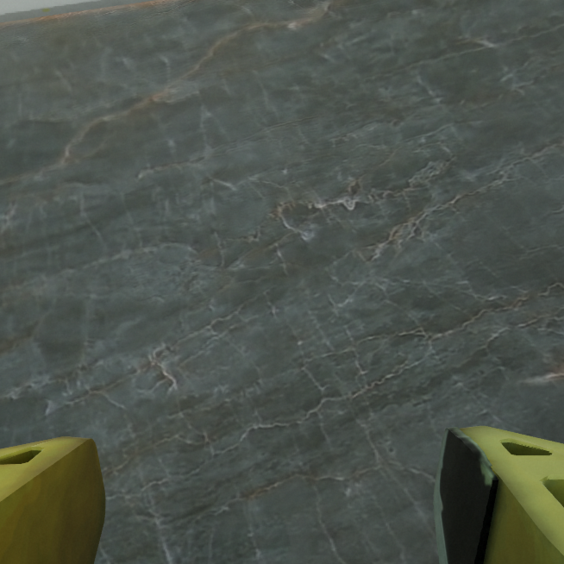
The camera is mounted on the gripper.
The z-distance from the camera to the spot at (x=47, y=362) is 258 mm.
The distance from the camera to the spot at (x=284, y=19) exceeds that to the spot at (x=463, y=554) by 330 mm.
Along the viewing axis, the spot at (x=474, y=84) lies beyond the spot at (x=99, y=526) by 238 mm.
